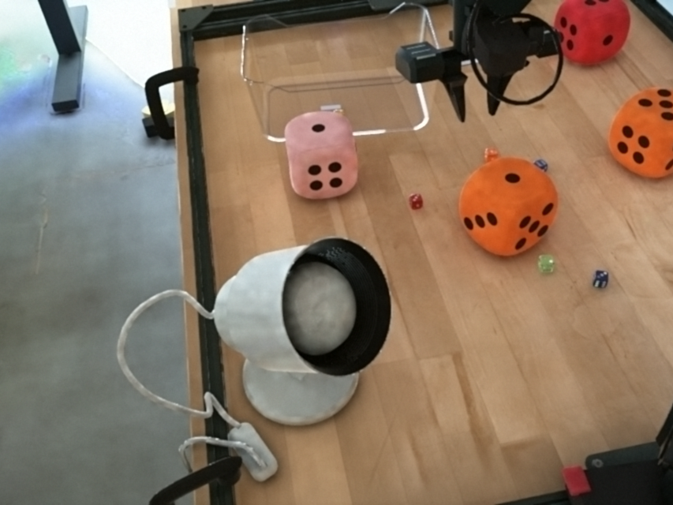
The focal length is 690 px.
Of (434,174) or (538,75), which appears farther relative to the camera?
(538,75)

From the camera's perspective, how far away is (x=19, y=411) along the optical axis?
1.545 meters

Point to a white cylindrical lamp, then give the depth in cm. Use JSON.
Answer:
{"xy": [327, 324], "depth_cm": 56.0}

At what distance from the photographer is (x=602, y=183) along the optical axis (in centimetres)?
85.3

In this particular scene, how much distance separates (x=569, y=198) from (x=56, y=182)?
5.521 ft

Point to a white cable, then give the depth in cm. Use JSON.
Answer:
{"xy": [259, 459], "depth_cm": 59.2}

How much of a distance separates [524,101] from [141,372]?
118.9 centimetres

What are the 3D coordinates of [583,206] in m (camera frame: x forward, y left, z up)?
(0.827, -0.295, 0.055)

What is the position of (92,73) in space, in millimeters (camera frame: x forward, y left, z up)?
(2486, 877, 643)

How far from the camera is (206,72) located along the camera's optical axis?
1.071 m

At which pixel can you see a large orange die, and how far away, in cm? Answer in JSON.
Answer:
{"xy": [523, 203], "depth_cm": 72.4}

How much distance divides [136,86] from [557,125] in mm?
1830

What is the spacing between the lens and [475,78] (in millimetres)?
1021

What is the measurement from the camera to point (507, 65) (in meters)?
0.743

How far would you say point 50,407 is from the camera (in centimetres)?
154.7

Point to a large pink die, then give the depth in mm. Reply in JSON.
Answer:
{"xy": [327, 158], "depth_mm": 809}

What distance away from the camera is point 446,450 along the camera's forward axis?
0.624m

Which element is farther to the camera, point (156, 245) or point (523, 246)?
point (156, 245)

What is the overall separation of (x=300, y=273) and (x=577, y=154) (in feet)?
1.620

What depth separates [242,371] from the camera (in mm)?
694
